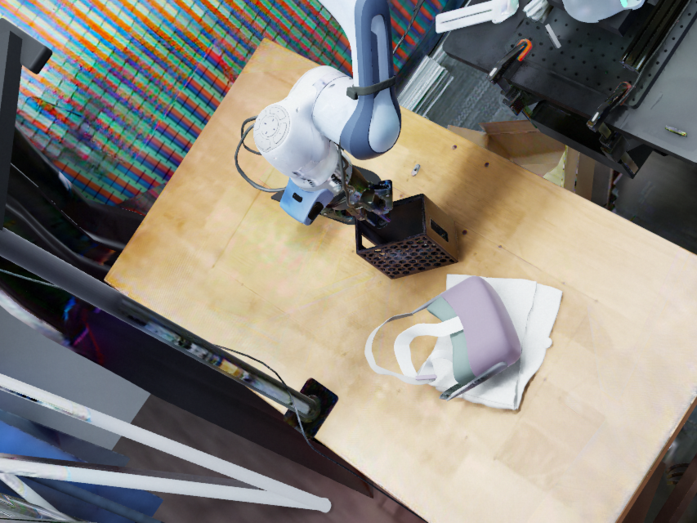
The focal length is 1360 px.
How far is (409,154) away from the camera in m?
2.51

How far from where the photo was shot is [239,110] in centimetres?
275.7

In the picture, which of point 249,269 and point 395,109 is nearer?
point 395,109

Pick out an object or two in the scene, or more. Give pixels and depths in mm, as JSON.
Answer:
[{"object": "headset", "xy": [487, 338], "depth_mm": 2177}, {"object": "white bracket", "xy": [496, 11], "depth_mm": 2548}, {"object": "black basket", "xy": [416, 210], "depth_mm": 2330}]

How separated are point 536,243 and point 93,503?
5.046ft

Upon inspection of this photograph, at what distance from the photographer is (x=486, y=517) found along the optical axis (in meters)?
2.18

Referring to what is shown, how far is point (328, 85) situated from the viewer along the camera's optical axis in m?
2.02

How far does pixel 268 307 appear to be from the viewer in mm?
2543

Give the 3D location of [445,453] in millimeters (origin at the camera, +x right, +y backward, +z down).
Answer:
(162, -2253, 319)

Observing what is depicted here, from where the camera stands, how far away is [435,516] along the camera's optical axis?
2.22 meters

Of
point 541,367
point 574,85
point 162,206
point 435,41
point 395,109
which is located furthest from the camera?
point 435,41

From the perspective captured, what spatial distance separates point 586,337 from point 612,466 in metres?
0.22

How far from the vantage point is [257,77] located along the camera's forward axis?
2765 millimetres

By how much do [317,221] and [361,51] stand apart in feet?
2.24

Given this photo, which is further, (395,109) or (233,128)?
(233,128)

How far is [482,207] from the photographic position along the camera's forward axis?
2389 millimetres

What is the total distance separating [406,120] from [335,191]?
18.77 inches

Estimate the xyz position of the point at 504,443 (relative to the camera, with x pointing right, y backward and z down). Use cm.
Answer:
(25.5, -220.7, 29.7)
